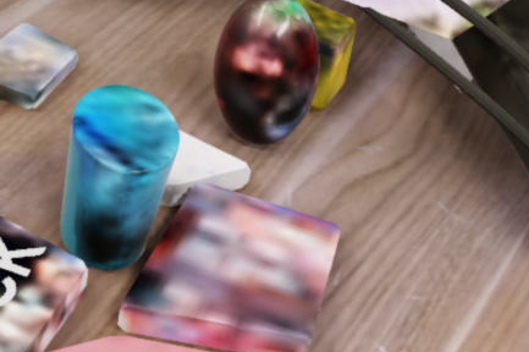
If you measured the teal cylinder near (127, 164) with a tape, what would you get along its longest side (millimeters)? It's about 78 millimeters long.
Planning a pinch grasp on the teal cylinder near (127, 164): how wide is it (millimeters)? Roughly 43 millimeters.
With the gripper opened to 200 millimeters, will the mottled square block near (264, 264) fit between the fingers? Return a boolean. True
